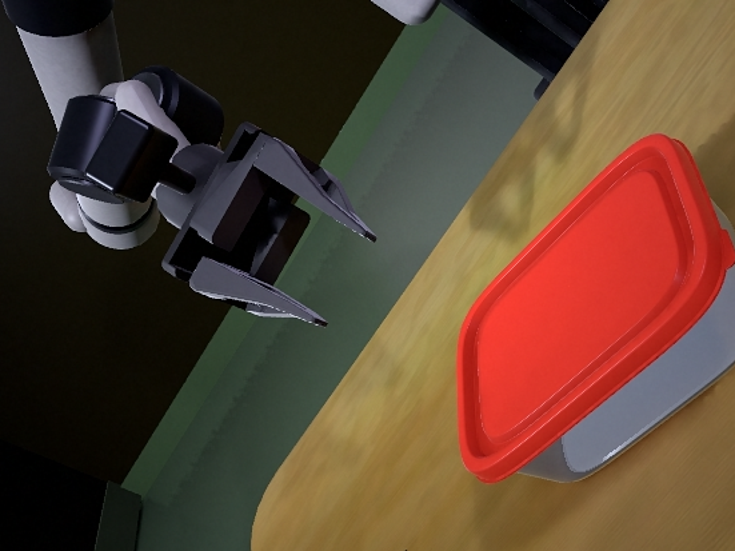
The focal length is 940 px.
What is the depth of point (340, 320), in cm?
226.9
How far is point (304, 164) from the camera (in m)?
0.567
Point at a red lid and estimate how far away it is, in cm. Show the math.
Pixel: (534, 387)
Edge pixels: (459, 437), (706, 189)
Size in pixels = √((706 - 459)² + (437 - 189)²) = 350 px
Real size ≈ 15.4 cm
Distance = focal length × real size / size in pixels = 940 × 15.4 / 350 = 41.4 cm
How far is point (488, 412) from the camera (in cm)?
42.2
